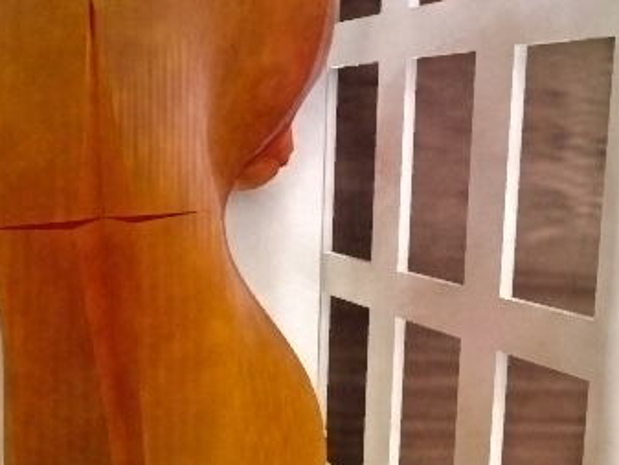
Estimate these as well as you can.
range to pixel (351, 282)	127 mm
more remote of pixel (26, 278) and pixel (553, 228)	Pixel (553, 228)
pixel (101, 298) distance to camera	65 mm
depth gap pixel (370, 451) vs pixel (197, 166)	55 mm
